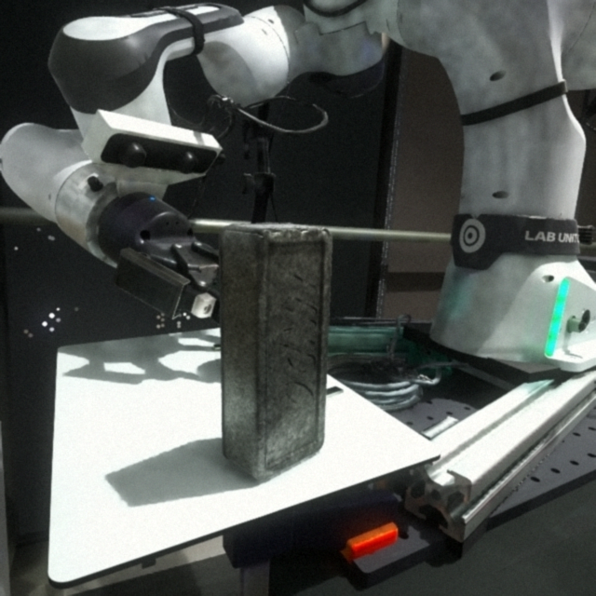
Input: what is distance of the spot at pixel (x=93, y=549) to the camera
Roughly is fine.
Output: Approximately 17 centimetres
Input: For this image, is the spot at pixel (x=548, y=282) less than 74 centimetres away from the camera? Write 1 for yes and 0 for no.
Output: 1
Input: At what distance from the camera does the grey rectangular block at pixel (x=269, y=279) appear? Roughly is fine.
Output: Approximately 20 centimetres
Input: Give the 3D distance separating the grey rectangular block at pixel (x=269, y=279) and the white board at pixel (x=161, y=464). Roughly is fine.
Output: Approximately 12 centimetres
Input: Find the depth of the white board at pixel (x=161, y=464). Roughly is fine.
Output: Approximately 23 centimetres
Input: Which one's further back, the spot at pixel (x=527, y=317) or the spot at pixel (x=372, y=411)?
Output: The spot at pixel (x=527, y=317)
